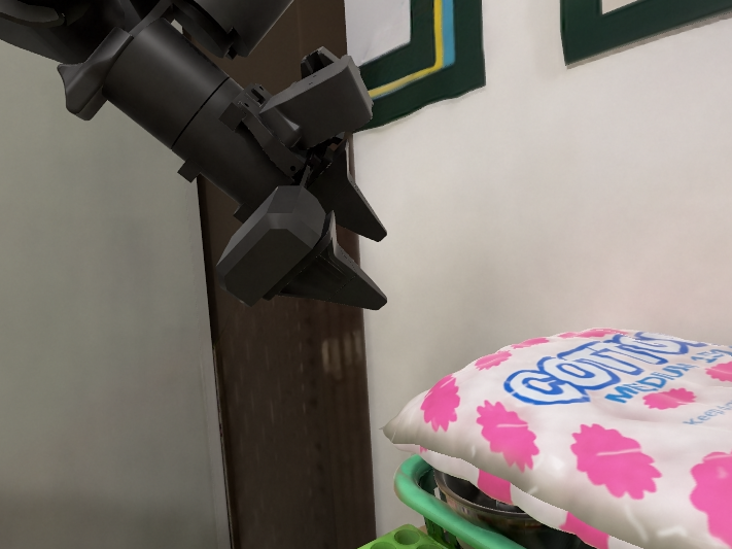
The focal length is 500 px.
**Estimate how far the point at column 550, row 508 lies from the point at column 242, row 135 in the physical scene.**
The real-world distance between the point at column 242, row 135 and the point at column 550, row 508 is approximately 24.0 centimeters.

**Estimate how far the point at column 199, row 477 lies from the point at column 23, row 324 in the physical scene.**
The real-world distance between the point at column 23, row 324 and the point at column 199, row 477 is approximately 38.7 centimeters.

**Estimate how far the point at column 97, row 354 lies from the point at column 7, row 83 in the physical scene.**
The real-world distance between the point at column 7, row 83 and the point at column 97, row 354 is approximately 41.1 centimeters.

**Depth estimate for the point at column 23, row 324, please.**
The camera sees the point at column 23, row 324 at a depth of 71.5 centimeters.

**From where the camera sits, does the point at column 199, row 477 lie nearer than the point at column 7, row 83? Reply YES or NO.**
NO

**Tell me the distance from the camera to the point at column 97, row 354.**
The point at column 97, row 354 has a depth from the camera of 77.5 centimeters.

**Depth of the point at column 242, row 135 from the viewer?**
The photo places the point at column 242, row 135 at a depth of 28.6 centimeters.

